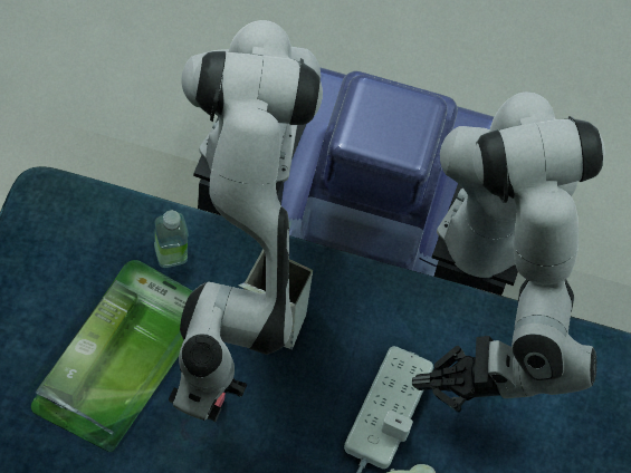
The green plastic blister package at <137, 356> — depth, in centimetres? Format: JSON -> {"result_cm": 386}
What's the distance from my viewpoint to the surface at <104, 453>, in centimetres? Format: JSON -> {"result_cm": 382}
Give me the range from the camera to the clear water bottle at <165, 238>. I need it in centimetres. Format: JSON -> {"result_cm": 388}
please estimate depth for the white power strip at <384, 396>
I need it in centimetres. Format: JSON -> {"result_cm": 388}
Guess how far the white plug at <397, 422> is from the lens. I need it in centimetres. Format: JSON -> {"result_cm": 380}
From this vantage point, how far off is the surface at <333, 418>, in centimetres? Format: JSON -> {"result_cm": 388}
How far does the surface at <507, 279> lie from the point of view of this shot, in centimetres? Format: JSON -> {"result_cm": 402}
